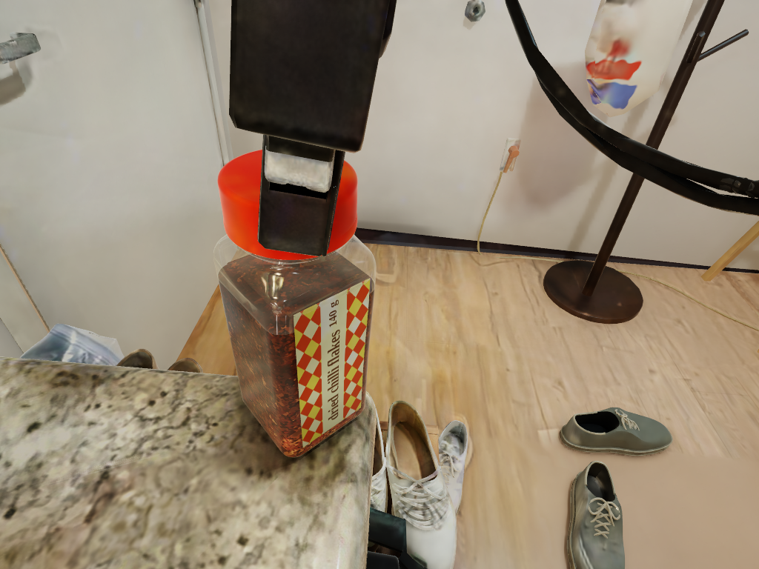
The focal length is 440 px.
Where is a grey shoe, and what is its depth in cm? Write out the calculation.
Location: (583, 427)
Edge pixels: (562, 426), (671, 435)
Span in pixels = sqrt((671 - 562)^2 + (435 - 426)^2) = 109 px
Actual span ≈ 29.9 cm
Distance from the camera = focal length * actual span / span in pixels = 440 * 29.9 / 109 = 120.7 cm
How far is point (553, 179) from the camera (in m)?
1.708
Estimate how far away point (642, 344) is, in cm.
154.2
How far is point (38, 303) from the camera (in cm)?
79.3
